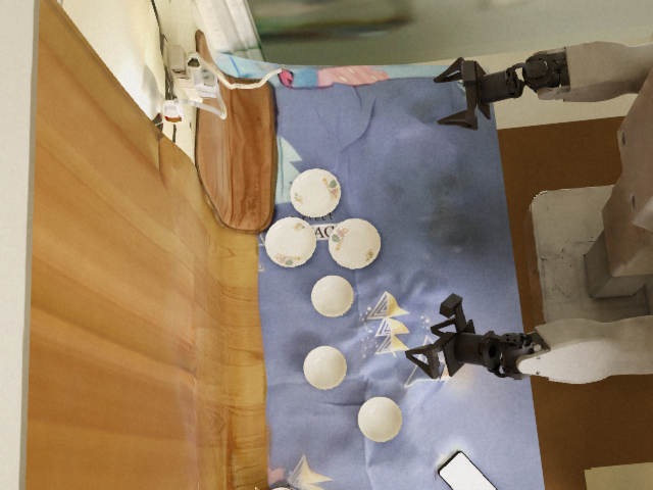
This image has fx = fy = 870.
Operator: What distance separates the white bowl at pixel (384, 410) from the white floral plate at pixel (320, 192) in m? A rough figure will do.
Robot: 0.5 metres.
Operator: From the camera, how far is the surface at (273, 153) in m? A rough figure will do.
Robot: 2.0 metres.
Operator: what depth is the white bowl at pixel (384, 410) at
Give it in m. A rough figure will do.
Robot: 1.8 metres.
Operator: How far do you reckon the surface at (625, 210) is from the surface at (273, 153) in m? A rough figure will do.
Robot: 0.8 metres.
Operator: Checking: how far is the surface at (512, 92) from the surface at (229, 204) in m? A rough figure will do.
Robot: 0.7 metres.
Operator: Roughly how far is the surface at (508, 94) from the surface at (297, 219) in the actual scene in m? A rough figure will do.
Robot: 0.5 metres.
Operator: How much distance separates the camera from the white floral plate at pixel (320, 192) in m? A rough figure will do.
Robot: 1.9 metres.
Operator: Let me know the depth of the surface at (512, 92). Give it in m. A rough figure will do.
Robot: 1.7 metres.
